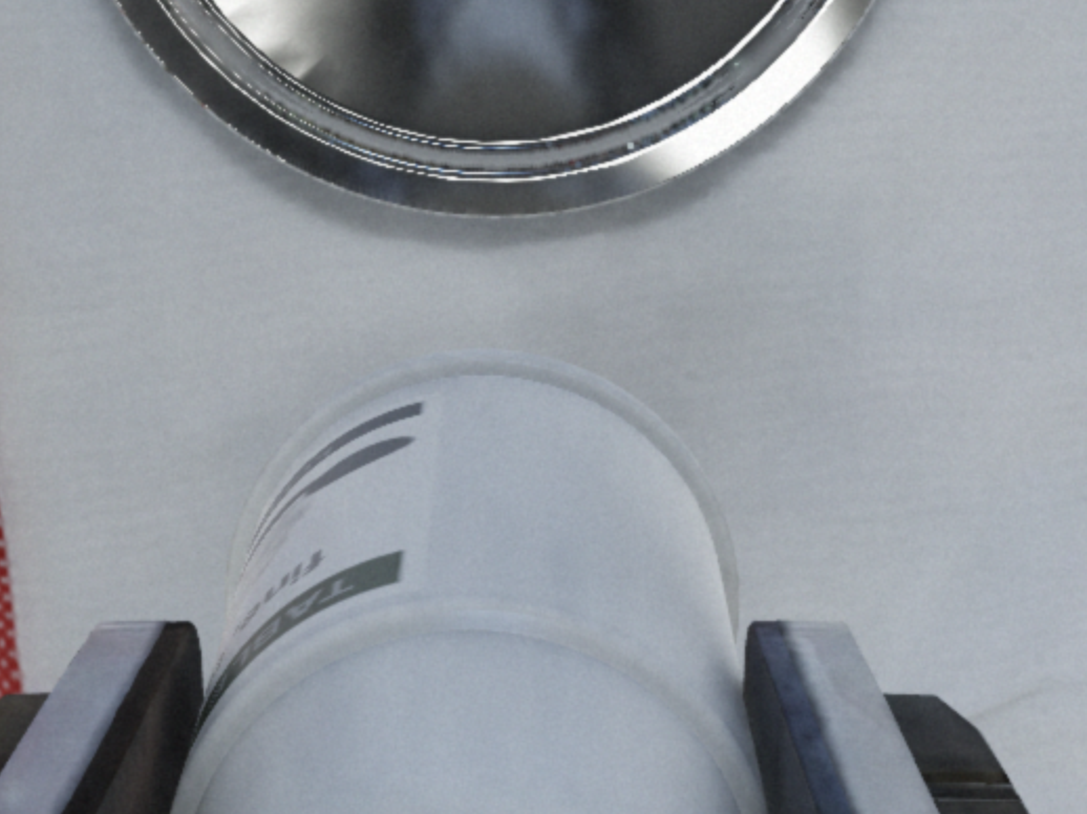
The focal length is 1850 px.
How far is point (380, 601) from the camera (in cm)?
11.3
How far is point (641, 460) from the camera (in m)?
0.151
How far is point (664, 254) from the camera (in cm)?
22.1
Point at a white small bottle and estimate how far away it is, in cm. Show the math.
Location: (477, 548)
Edges: (178, 783), (761, 783)
Apparent size = 761 - 178 = 583 px
True size ≈ 3.5 cm
Distance from the camera = focal length · true size / apparent size = 1850 · 3.5 / 583 = 11.1 cm
